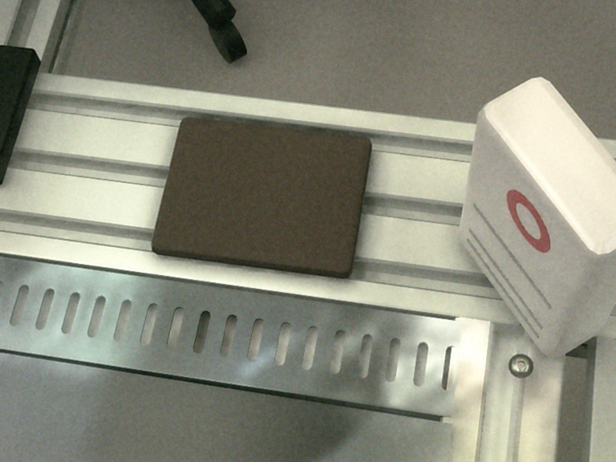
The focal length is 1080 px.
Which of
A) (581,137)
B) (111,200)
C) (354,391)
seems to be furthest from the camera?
(111,200)

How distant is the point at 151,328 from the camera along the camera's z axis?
44.2cm

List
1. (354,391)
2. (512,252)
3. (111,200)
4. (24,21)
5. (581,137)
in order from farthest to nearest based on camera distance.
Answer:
(24,21)
(111,200)
(354,391)
(512,252)
(581,137)

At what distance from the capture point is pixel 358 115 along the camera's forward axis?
18.49 inches

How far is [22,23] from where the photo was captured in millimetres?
512

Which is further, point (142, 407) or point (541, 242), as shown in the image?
point (142, 407)

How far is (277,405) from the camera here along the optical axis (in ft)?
1.37

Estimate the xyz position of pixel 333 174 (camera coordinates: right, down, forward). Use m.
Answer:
(0.011, -0.024, 0.448)

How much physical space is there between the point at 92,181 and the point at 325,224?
105 mm

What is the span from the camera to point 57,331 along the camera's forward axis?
0.44 meters

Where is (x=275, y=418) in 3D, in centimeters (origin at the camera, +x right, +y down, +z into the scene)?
(-1.3, 7.2, 41.5)

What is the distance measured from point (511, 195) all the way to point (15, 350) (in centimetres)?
21.0

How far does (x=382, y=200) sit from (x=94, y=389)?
0.14 m

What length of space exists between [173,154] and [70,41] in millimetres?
107

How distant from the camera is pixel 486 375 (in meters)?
0.42

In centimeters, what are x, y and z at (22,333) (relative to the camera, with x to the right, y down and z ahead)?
(-11.6, 4.2, 43.8)

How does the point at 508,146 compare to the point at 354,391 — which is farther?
the point at 354,391

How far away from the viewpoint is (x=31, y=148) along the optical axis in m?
0.47

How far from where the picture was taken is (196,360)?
16.88 inches

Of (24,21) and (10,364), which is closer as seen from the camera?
(10,364)

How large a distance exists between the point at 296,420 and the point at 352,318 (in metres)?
0.05

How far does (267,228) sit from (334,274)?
3.3 cm

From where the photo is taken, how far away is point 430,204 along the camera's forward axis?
45.2cm
